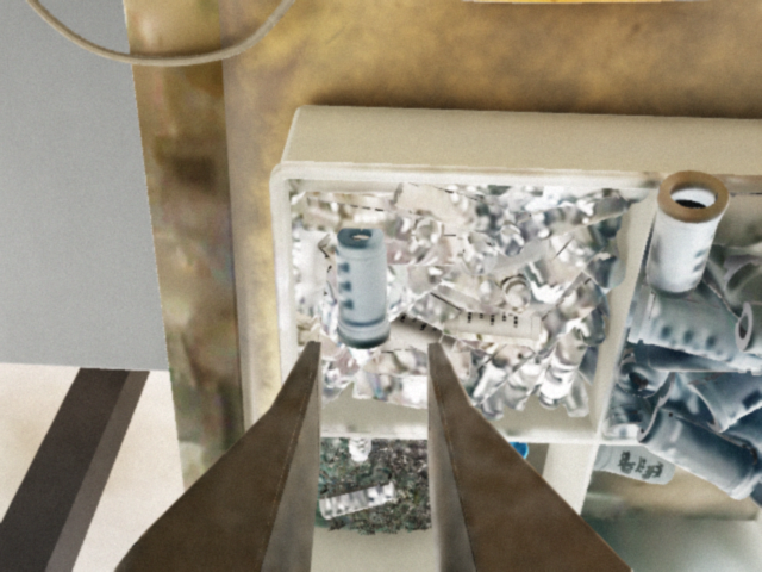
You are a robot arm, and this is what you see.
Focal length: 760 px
remaining gripper advance to the small grey cylinder near (x=363, y=327)? Give it in cm.
That'd be 2.6 cm.
In the image from the wrist camera, what shift lines the gripper up on the small grey cylinder near (x=363, y=327)? Give it in cm.
You'd go 0.3 cm to the left and 0.5 cm up.
Which of the point at (x=101, y=166) or the point at (x=337, y=527) is nearest the gripper's fingertips?
The point at (x=337, y=527) — that one's closer.
how far to strafe and how far to raise or lower to aim at the point at (x=382, y=471)
Give it in cm.
0.2 cm to the right and 8.1 cm down, then it's aligned.
Report the distance the point at (x=382, y=471) lies ahead of the fingertips along the gripper's heading. Give it in cm.
About 8.2 cm.
